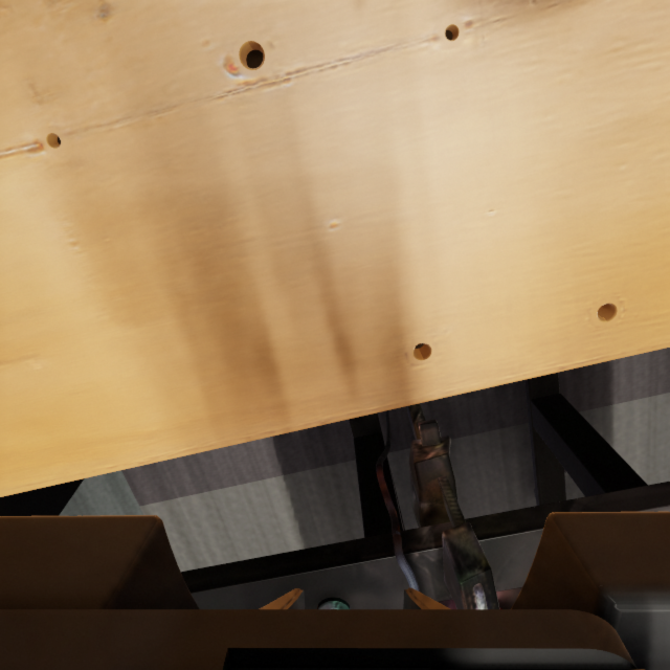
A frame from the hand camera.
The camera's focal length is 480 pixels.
Prompt: Report fingertip-to-point at (339, 592) range. I need it in millimetres.
Response: 163 mm

Prompt: how far sideways is the point at (276, 562) from the tool tip
I need it in millimetres.
Response: Left 44 mm

Prompt: gripper pushed 65 mm where it points... still short of the point at (292, 297)? Return a boolean.
Response: True

Prompt: In the wrist camera image, what side-to-side and up-down translation aligns the tool tip with the point at (292, 297) in millimetres?
Response: Left 25 mm, then up 70 mm

Prompt: Along the direction of approach, how far does the point at (276, 562) lie ahead of the tips in millimetres?
Response: 117 mm

